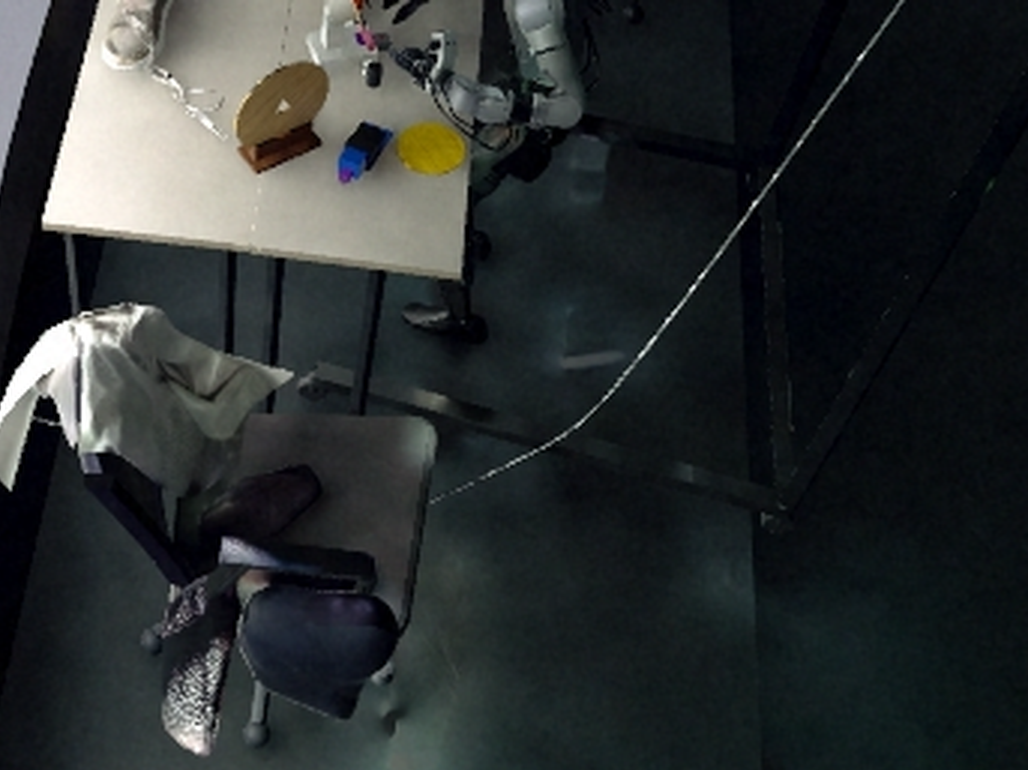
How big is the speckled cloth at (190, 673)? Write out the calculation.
Real size ≈ 28.7 cm
Edges: (178, 742), (206, 588)
Size in pixels = √((206 − 178)² + (742 − 588)²) = 157 px
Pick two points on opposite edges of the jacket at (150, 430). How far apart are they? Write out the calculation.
Real size ≈ 43.4 cm
Edges: (19, 368), (232, 470)
Size in pixels = √((232 − 19)² + (470 − 368)²) = 236 px
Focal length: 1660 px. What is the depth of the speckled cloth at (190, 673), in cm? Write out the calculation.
Distance from the camera = focal length × real size / size in pixels = 1660 × 28.7 / 157 = 303.5 cm
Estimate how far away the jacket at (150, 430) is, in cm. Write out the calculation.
Distance from the camera = focal length × real size / size in pixels = 1660 × 43.4 / 236 = 305.3 cm
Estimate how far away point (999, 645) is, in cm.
354.8
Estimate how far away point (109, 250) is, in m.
4.040
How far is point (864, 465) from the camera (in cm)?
378.4
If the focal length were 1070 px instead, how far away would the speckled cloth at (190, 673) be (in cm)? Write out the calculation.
Distance from the camera = focal length × real size / size in pixels = 1070 × 28.7 / 157 = 195.6 cm
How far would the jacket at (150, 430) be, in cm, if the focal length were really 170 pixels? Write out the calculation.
Distance from the camera = focal length × real size / size in pixels = 170 × 43.4 / 236 = 31.3 cm
